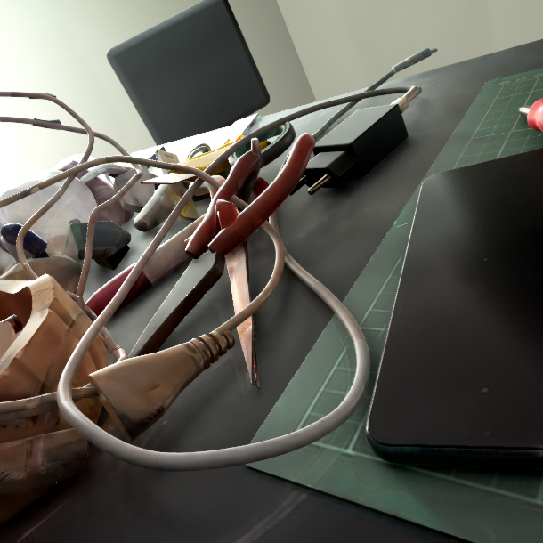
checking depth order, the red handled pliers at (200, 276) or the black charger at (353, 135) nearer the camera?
the red handled pliers
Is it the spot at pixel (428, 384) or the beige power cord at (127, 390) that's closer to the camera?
the spot at pixel (428, 384)
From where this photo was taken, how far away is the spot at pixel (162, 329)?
23.7 cm
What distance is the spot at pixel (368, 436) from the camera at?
14.0 cm
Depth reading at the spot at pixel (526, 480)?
12.1 cm
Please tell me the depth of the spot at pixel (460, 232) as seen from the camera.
19.7 cm
